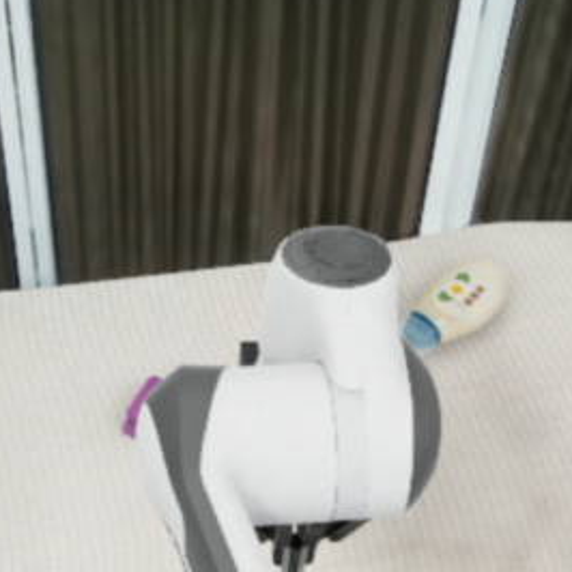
<question>Would you mind estimating how wide the cream mayonnaise bottle at (444, 306) is?</question>
<answer>0.07 m</answer>
<question>Let me know the depth of the cream mayonnaise bottle at (444, 306).</question>
<answer>1.64 m</answer>
